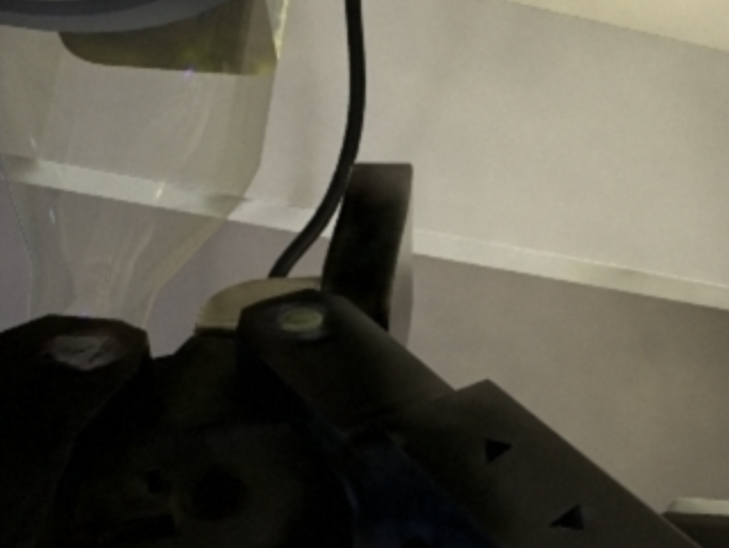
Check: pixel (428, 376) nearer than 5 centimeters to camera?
No.
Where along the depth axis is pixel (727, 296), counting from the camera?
49.3 centimeters.
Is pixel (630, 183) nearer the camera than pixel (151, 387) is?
No.
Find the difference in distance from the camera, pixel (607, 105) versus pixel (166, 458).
39.2 centimeters.
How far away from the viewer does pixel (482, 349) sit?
49.4 centimeters.
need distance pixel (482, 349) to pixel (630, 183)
8.6 centimeters.
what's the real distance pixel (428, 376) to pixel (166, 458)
2.5 centimeters.
